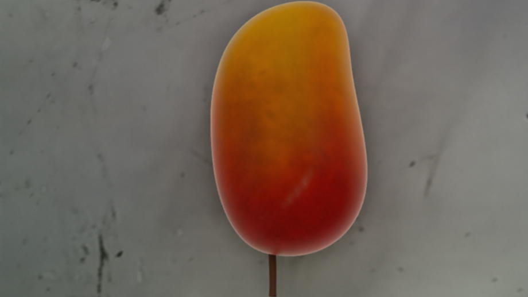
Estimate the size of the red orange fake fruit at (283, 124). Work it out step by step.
Actual span ≈ 7.5 cm
Edge pixels: (265, 10), (305, 254)
Span in the image = √((305 − 265)² + (254 − 10)²) = 247 px
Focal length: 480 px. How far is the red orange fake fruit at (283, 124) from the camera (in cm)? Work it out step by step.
Depth = focal length × actual span ÷ span in the image = 480 × 7.5 ÷ 247 = 14.6 cm
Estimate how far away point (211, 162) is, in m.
0.179
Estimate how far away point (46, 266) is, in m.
0.174
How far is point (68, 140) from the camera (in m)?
0.180
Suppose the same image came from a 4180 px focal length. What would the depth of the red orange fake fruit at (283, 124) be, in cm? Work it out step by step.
Depth = focal length × actual span ÷ span in the image = 4180 × 7.5 ÷ 247 = 126.9 cm
